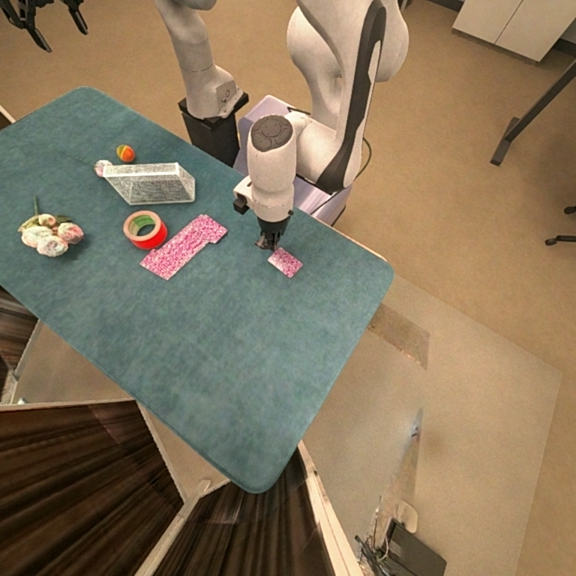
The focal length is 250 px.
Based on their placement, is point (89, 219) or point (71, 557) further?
point (89, 219)

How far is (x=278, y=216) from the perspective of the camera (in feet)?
1.734

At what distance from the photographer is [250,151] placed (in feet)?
1.353

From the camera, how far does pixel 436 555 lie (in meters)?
1.051

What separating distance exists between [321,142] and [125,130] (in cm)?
84.1

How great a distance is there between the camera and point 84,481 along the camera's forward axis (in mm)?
625

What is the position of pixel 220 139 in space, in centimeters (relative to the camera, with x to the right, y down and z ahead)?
(-26.6, -58.6, 99.6)

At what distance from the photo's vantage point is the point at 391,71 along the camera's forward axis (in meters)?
0.532

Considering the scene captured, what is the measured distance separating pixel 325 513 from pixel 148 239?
2.442 feet

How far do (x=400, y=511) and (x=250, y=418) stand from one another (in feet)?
3.417

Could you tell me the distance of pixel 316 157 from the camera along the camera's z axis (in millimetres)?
449

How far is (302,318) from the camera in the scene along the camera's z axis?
0.683 meters

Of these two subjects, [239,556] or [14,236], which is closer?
[239,556]

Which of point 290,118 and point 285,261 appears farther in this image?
point 285,261

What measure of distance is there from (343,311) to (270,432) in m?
0.350

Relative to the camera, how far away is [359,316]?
2.272 feet

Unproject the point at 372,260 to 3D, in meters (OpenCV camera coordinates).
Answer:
(0.254, -0.082, 0.758)
